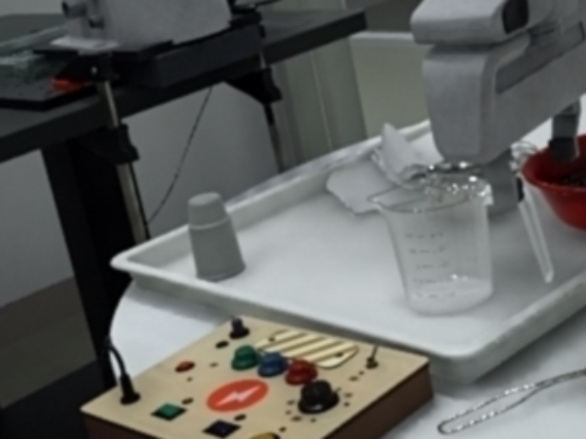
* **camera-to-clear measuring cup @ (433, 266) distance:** 90.5 centimetres
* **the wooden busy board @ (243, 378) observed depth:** 83.9 centimetres
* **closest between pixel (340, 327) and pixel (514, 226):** pixel (340, 327)
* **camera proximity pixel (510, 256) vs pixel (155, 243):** pixel (510, 256)
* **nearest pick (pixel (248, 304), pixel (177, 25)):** pixel (248, 304)
